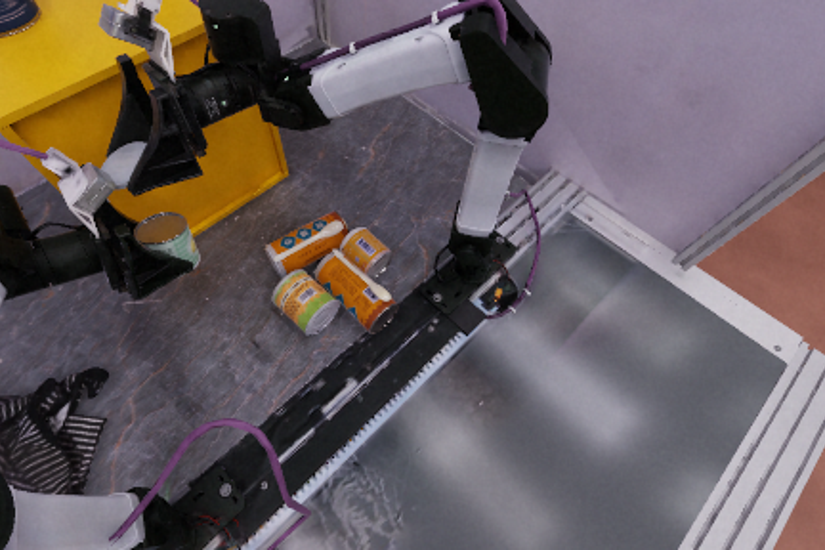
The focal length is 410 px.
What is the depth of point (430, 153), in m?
0.922
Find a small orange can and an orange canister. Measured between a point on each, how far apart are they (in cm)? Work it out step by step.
Small orange can: pixel (377, 260), depth: about 72.1 cm
Orange canister: pixel (377, 312), depth: about 66.1 cm
Offset in the image plane: about 8.4 cm
Depth offset = 72.1 - 66.1 = 6.0 cm
Straight-line distance = sqrt(offset in the image plane^2 + depth offset^2) = sqrt(8.4^2 + 6.0^2) = 10.3 cm
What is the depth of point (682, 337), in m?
0.710
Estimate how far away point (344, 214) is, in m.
0.840
